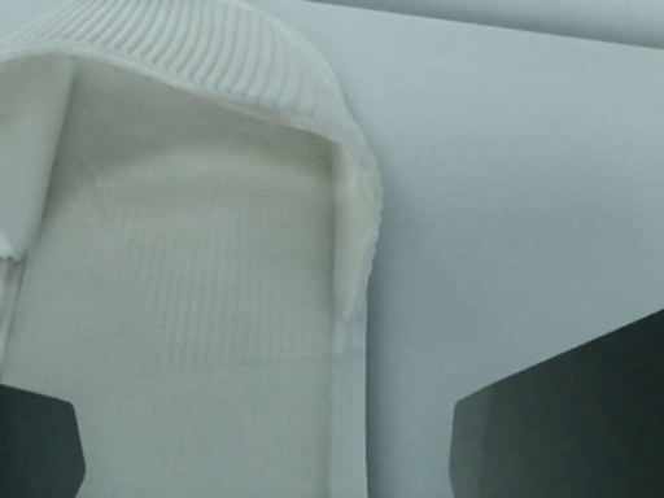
### Assess if pixel (186, 223) is at a larger distance from the camera than pixel (381, 13). Yes or no?
no

### Can you tell how much farther the camera is from pixel (544, 162) than from pixel (330, 109)? Write numbers in words.
seventy-one millimetres

### Estimate the distance that separates pixel (269, 459) and pixel (381, 13). Write numbers in words.
two hundred sixteen millimetres

### At what distance from the camera does pixel (269, 459) appear? Write numbers in words.
one hundred thirty millimetres

### what depth is pixel (387, 265) at
Write numbers in words.
one hundred eighty-one millimetres

### Is pixel (418, 352) more than 100 millimetres from where the picture was taken? Yes or no?
yes

